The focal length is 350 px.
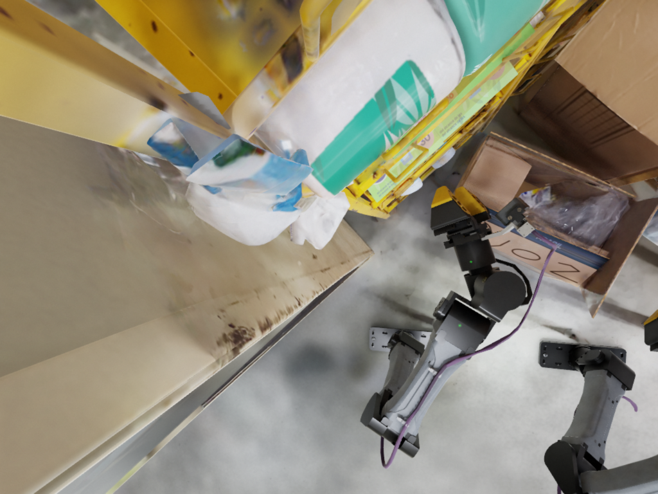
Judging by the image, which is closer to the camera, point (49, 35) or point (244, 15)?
point (49, 35)

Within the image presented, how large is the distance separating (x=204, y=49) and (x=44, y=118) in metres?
0.08

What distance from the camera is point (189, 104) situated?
0.12 meters

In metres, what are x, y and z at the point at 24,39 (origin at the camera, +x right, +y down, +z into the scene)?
(-0.054, -0.037, 0.063)

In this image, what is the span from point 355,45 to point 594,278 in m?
0.79

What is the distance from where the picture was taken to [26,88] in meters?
0.07

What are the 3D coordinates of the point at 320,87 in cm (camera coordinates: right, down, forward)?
(-0.4, -7.5, 16.7)

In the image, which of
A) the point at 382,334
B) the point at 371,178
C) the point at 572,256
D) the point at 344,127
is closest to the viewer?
the point at 344,127

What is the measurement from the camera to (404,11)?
6.22 inches

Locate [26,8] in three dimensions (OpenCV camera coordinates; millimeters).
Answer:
(-60, -47, 70)

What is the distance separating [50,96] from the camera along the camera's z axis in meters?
0.07

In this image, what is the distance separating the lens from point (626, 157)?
711 mm

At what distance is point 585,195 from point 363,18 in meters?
0.79

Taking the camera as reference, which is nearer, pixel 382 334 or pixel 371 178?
pixel 371 178

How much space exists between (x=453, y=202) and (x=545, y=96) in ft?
1.40

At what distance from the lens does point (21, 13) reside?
67mm

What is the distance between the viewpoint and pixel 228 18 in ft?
0.44

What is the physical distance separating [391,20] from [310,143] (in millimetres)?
65

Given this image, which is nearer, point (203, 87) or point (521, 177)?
point (203, 87)

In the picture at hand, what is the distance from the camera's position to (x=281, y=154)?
0.18 meters

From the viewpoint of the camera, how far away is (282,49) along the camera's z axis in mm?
129

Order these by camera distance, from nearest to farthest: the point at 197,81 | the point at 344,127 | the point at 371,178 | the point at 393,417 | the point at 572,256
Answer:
the point at 197,81, the point at 344,127, the point at 371,178, the point at 393,417, the point at 572,256

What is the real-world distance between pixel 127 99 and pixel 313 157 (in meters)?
0.10
